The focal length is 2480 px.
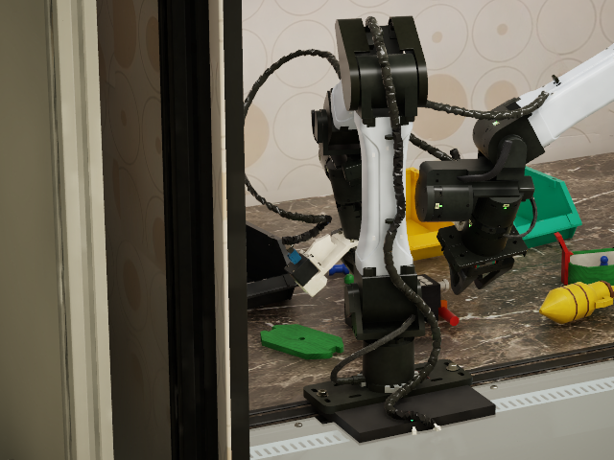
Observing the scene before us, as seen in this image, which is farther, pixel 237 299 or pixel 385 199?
pixel 385 199

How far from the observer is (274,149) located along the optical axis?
3.729 meters

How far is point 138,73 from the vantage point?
2.664 metres

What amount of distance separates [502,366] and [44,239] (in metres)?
0.719

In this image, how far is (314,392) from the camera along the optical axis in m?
2.951

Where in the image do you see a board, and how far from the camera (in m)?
(291, 342), 3.150 m

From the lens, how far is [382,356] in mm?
2935

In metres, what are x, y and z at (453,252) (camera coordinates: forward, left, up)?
(3.099, -0.183, -0.028)

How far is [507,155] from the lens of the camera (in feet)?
9.817

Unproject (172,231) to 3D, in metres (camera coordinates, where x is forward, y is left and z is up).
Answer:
(2.531, 0.137, -0.001)

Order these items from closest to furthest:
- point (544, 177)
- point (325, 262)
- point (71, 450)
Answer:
1. point (71, 450)
2. point (325, 262)
3. point (544, 177)

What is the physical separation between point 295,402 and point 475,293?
0.438 meters

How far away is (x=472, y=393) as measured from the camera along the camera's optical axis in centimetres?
296.3

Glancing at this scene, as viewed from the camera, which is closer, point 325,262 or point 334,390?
point 334,390

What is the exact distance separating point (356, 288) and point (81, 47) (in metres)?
0.690

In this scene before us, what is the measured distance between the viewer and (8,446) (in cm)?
286.5

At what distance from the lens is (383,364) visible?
293.8cm

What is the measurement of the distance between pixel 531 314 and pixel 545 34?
741 mm
